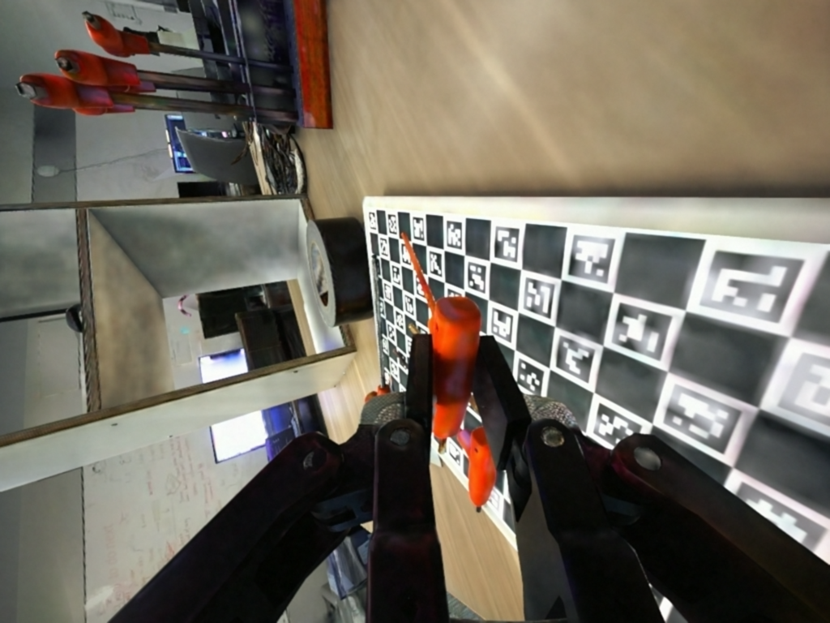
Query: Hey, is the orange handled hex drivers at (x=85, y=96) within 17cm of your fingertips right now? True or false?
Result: False.
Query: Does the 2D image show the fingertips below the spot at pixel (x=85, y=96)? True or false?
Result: True.
